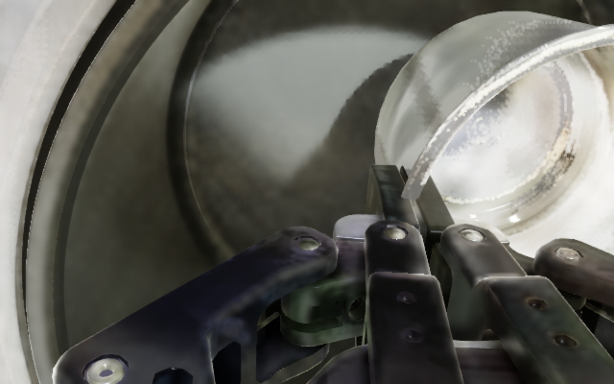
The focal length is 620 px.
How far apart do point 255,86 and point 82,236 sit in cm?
12.5

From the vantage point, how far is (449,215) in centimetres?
14.3

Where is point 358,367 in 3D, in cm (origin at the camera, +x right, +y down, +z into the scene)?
(0.8, 2.7, 9.5)

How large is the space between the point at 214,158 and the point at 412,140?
0.121m

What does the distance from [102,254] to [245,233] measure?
0.117 m

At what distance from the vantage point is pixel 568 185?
0.780ft

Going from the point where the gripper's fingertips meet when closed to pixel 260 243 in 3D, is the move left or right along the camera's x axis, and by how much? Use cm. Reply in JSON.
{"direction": "left", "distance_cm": 3.4}

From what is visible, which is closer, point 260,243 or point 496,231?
point 260,243

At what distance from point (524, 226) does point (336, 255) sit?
0.144 meters

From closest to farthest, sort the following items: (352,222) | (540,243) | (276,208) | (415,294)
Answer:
(415,294) → (352,222) → (540,243) → (276,208)

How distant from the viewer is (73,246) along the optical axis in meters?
0.140

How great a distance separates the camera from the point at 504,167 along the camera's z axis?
240 mm

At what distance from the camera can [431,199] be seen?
0.150m

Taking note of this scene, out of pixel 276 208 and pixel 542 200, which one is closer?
pixel 542 200

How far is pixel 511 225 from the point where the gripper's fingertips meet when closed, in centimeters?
9.0

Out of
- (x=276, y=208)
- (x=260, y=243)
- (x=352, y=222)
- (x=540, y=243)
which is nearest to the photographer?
(x=260, y=243)

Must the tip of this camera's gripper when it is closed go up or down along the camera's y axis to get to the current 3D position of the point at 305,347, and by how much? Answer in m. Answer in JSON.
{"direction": "down", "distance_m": 0.031}

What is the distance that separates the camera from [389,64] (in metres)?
0.256

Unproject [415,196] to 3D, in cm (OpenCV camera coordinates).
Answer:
(2.6, 0.1, 14.9)

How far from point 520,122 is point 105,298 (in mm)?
159

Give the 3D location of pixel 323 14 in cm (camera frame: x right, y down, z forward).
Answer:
(0.7, -7.1, 24.5)

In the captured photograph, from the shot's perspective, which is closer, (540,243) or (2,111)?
(2,111)

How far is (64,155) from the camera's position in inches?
4.73

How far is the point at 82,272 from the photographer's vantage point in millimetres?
152

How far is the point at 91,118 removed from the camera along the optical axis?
119 millimetres

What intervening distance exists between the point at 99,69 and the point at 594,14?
21.7cm

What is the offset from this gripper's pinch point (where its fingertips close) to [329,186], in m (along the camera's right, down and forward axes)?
(-0.015, -0.004, 0.103)
